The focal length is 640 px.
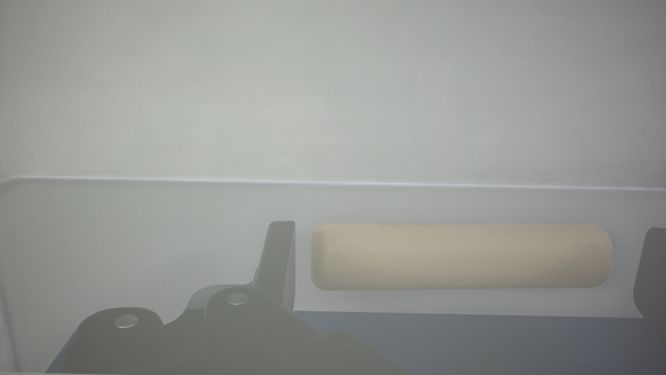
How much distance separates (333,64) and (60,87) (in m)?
0.071

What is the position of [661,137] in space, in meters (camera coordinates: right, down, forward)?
(0.086, -0.013, 0.167)

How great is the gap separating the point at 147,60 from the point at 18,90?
35mm

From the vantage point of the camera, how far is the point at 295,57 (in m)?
0.161

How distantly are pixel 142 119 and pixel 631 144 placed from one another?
0.421ft

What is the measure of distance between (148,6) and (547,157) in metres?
0.109

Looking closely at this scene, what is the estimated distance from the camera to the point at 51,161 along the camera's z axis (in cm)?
17.2

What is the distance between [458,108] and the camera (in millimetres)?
165

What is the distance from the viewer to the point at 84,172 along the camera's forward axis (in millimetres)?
173

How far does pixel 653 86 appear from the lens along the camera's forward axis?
162mm

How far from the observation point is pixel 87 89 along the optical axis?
0.165 meters

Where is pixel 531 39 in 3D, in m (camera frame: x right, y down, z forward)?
(0.049, -0.037, 0.159)

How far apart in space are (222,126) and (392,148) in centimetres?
4.5

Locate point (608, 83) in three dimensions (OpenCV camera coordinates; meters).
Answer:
(0.070, -0.026, 0.162)

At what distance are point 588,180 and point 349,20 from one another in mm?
77

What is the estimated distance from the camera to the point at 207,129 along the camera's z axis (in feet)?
0.552

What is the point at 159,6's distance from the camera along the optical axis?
0.157 meters

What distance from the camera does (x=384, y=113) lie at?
16.6 centimetres
